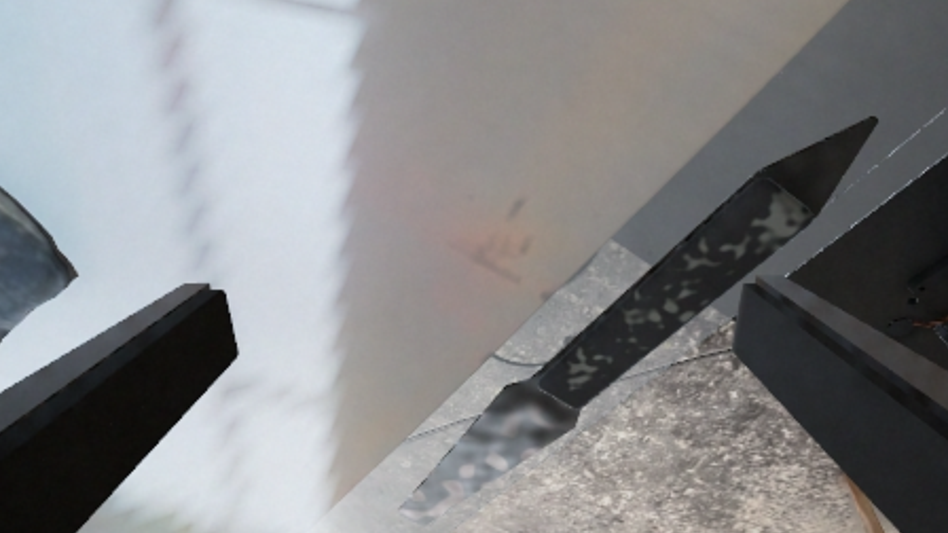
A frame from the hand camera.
(1) Should you shift left or right to be lined up with pixel (781, 159)?
Solution: Going by the photo, right.
(2) So is the dark pointed knife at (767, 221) left of the fingers, or right of them?
Solution: Right for the dark pointed knife.
(3) Advance the TCP 2 cm along its approach direction: would it remain short of the dark pointed knife? (yes/no)
Solution: Yes
